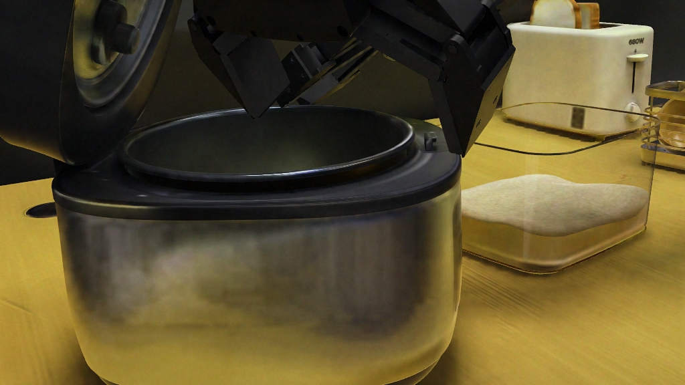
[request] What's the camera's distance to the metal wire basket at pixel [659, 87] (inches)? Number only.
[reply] 39.8
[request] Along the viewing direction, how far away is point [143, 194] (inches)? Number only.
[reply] 17.4
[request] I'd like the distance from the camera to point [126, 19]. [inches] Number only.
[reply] 20.4
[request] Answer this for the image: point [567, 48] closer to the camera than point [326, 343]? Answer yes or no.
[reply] no
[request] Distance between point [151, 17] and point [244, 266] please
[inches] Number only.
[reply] 10.1
